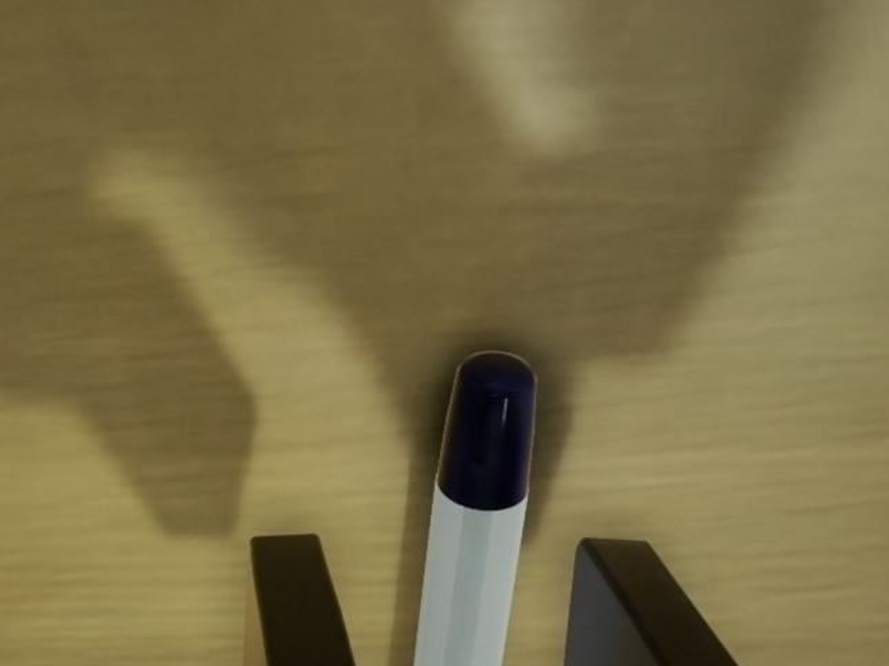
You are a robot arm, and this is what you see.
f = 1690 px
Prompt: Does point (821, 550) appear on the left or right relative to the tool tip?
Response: That's right.

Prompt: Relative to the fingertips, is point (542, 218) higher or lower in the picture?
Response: Point (542, 218) is higher in the picture.

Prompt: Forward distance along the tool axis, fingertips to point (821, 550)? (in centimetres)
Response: 1.7cm in the pointing direction.

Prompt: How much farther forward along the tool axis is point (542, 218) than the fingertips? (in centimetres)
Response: About 0.7cm, forward only.

